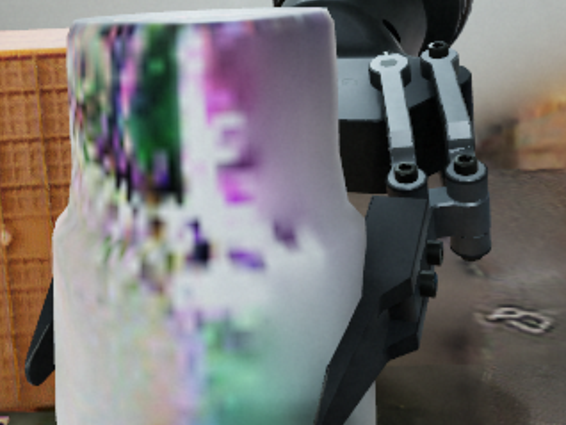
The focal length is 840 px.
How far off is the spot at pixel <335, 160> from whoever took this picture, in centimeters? Approx. 17.7 centimeters.
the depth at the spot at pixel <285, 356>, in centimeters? Approx. 16.3 centimeters.
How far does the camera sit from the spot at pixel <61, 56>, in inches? Approx. 35.0 inches.
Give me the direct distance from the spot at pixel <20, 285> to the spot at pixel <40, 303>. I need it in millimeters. Approx. 30 millimeters.
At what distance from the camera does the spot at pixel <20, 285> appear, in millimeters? Approx. 951 millimeters.
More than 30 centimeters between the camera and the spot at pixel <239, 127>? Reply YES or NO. NO.
